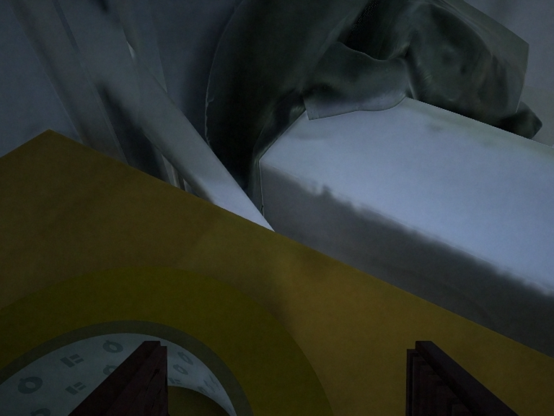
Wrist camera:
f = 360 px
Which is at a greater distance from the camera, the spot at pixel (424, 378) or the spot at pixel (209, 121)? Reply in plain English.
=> That would be the spot at pixel (209, 121).
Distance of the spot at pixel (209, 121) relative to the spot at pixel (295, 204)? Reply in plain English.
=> The distance is about 11.4 centimetres.
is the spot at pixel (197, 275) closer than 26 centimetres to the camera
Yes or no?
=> yes
